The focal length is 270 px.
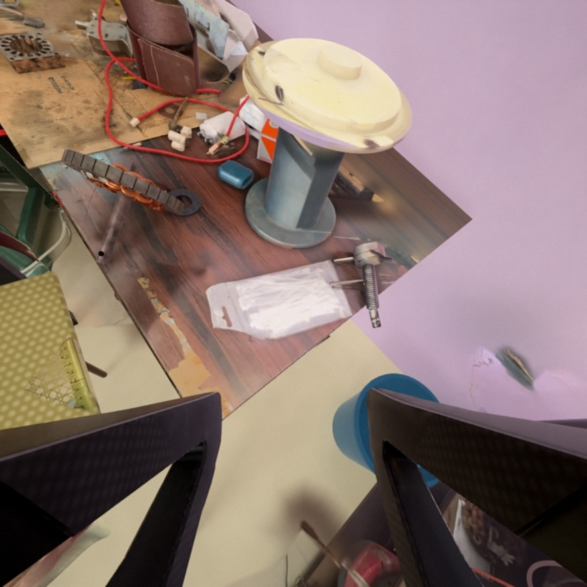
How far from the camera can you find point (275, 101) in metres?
0.241

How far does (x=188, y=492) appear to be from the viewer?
0.058 metres

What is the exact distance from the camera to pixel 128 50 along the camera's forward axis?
0.516 m

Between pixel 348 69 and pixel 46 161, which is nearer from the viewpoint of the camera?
pixel 348 69

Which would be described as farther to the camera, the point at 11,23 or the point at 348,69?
the point at 11,23

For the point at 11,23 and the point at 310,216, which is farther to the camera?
the point at 11,23

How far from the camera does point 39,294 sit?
579 mm

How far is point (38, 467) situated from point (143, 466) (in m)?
0.018

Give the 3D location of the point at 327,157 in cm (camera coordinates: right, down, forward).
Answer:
(3.9, -15.6, 31.5)

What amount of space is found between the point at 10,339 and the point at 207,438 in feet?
2.317

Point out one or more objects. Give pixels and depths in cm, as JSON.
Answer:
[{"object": "red cable", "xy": [108, 66], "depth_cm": 49.1}, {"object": "cream round disc", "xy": [325, 102], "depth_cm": 23.5}, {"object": "dark grey ring", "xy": [188, 212], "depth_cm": 40.2}, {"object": "dark blue grey spool", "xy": [287, 221], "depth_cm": 40.7}, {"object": "dark grey round armature", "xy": [148, 192], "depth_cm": 29.3}]

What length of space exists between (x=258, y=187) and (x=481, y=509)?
0.465 m

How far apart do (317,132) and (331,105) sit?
2.6 centimetres

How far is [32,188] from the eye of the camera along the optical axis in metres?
1.060

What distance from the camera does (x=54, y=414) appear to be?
496 millimetres

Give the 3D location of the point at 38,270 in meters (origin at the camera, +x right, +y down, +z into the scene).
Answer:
(-0.939, -0.085, 1.010)

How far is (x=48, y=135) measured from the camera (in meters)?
0.409

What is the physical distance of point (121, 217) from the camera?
331 millimetres
